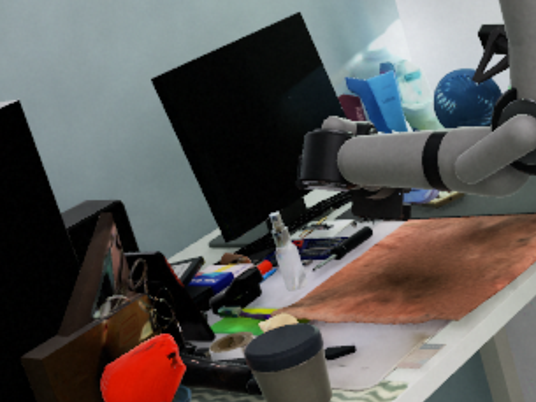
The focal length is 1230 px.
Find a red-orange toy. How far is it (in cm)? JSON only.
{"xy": [134, 369], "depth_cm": 135.5}
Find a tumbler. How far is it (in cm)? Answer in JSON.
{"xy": [304, 399], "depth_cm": 126.5}
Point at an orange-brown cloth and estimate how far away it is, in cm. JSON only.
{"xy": [466, 251], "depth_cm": 157.1}
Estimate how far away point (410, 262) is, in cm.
159.8
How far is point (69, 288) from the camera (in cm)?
143.2
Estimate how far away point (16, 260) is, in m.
1.381
